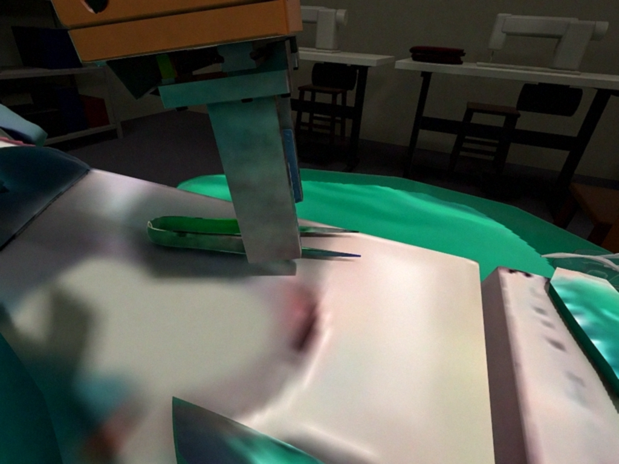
- How far does the camera sit from point (2, 141) (m)? Round it.
= 0.29
- Of the two, point (280, 223) and point (424, 235), which one is farther back?
= point (424, 235)
- How far into the scene is point (115, 16), counting from the camera (m)? Round it.
= 0.06
- What distance separates point (178, 408) from the camera (m)? Round it.
= 0.09
- Please tell me the depth of point (306, 226) as seen from the camera. Give it in m. Round it.
= 0.19
- i need the depth for point (222, 133)
Give it in m. Round it.
= 0.12
